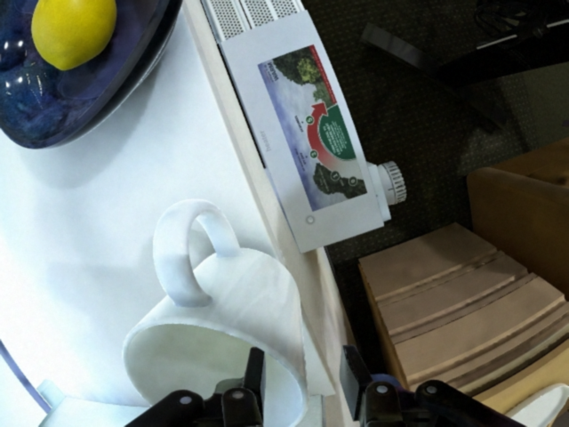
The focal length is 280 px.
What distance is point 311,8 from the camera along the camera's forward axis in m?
0.778

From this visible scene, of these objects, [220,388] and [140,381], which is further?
[140,381]

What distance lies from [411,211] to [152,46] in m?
0.987

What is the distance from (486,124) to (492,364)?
88.9 cm

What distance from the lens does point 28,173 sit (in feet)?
0.640

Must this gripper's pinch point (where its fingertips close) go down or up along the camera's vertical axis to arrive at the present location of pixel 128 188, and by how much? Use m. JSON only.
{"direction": "up", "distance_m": 0.096}

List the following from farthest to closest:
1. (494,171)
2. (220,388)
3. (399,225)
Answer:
(399,225) → (494,171) → (220,388)

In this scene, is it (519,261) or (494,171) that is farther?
(494,171)

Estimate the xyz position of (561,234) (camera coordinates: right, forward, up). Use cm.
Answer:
(63.3, 41.0, -4.8)

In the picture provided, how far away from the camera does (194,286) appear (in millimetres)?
98

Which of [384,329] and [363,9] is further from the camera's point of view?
[363,9]

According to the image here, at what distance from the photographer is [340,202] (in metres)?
0.350

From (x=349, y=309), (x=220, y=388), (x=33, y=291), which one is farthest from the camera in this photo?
(x=349, y=309)

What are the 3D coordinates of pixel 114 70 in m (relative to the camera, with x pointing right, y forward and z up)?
(-0.124, 0.158, 0.104)

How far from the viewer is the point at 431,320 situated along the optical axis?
0.519 metres

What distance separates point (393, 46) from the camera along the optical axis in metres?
0.739

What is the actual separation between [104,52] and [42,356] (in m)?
0.439

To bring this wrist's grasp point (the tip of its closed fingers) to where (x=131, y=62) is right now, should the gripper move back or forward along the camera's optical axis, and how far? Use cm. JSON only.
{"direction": "back", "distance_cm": 2.5}

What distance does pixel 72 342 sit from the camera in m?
0.251

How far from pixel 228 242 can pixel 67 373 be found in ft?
1.262

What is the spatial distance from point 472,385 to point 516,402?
0.434 feet

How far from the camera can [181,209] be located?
104 mm

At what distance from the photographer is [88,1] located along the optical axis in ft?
0.335

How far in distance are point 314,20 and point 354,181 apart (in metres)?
0.767

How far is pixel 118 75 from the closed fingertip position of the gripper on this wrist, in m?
0.171

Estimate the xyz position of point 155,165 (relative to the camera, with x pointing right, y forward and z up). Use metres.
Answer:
(-0.093, 0.184, 0.035)

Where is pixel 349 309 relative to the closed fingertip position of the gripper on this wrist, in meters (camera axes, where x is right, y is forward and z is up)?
(0.260, 0.951, -0.318)
